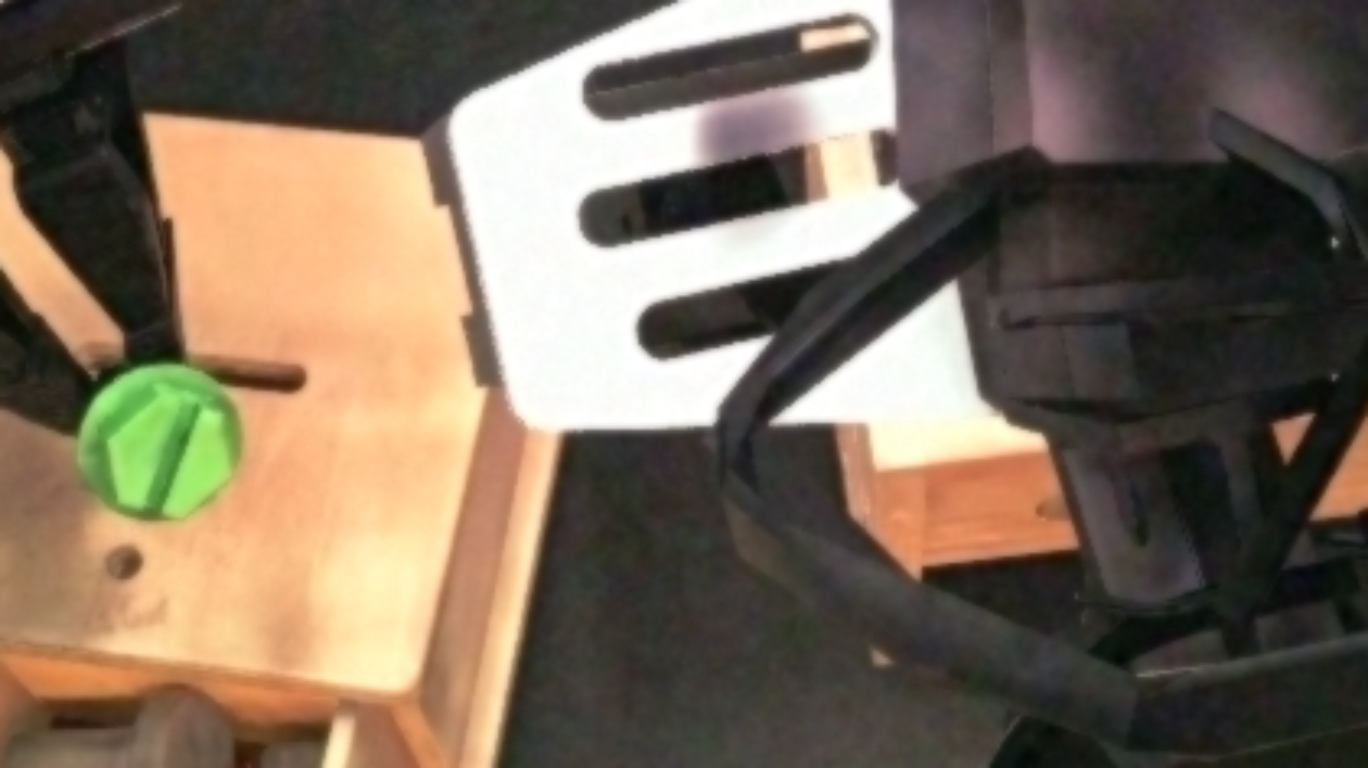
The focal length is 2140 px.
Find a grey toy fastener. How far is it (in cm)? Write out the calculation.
Location: (190, 727)
Endpoints: (4, 759), (233, 759)
Apparent size = 233 - 4 = 229 px
Actual size ≈ 6.0 cm
Distance from the camera = focal length × actual size / apparent size = 2140 × 6.0 / 229 = 56.1 cm
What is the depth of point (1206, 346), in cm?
23.1
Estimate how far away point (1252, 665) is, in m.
0.119
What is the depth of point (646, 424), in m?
0.262
